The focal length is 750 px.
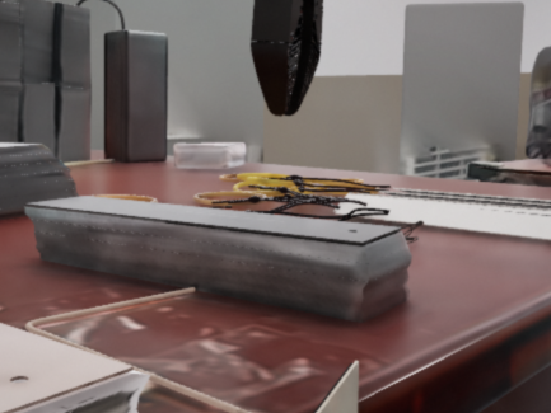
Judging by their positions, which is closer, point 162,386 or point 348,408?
point 348,408

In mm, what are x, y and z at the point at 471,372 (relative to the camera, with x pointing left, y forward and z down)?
(-48, 186, 41)

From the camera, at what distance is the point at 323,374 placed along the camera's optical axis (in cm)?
16.1

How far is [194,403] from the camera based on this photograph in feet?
0.470

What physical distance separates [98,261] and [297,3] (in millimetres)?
292

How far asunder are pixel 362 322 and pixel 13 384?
10.2cm

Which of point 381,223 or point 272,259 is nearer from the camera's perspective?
point 272,259

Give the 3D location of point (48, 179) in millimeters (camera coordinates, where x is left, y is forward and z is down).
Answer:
(122, 399, -14)

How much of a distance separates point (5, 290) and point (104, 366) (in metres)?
0.111

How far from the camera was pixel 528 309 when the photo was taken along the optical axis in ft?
0.715

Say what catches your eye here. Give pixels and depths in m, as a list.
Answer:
- white tag [406,211]: 0.377 m
- grey card [325,233]: 0.214 m

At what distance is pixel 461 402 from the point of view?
0.600 feet

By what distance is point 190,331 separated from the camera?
189 millimetres

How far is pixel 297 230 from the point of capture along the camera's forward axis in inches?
8.56

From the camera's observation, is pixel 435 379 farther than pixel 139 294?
No

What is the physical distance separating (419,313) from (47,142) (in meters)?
0.512

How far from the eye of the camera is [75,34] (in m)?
0.670

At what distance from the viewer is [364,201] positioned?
0.402 m
